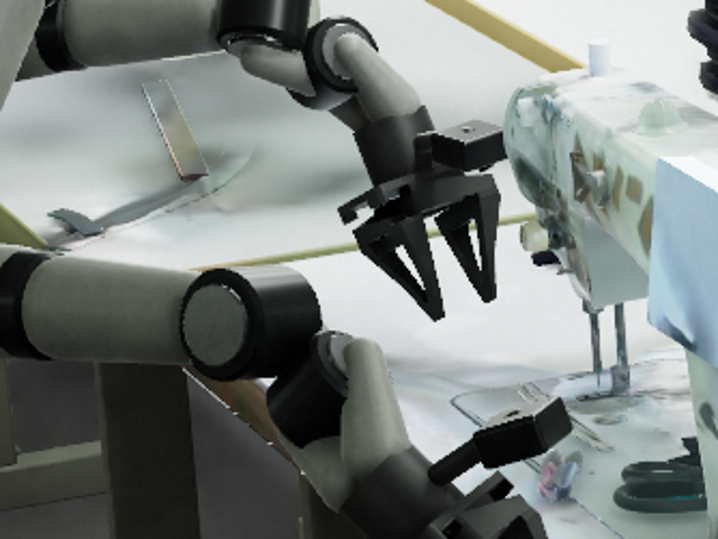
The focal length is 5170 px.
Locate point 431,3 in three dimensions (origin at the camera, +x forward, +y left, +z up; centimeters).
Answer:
(491.7, -6.9, 25.4)

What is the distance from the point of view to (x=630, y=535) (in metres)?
3.320

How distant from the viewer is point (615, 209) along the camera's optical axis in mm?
3374

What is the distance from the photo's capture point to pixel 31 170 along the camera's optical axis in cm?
432.1

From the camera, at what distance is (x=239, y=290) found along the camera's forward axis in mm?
2889

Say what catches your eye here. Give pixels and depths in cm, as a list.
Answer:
- grey strip (243, 151): 431.7 cm

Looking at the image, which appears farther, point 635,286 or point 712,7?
point 712,7

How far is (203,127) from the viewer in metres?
4.416

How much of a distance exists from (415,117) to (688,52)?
917 millimetres

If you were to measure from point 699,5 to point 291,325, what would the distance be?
1869mm

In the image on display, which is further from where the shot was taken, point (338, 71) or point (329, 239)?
point (329, 239)

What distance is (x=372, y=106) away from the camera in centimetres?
366.1

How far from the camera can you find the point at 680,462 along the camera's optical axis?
11.309ft

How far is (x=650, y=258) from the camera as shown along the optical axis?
3305 mm

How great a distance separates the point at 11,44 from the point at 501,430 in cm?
49.7

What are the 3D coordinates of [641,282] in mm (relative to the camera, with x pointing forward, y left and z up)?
(3540, -193, -9)

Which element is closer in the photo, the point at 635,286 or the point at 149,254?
the point at 635,286

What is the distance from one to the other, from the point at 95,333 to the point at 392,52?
5.549ft
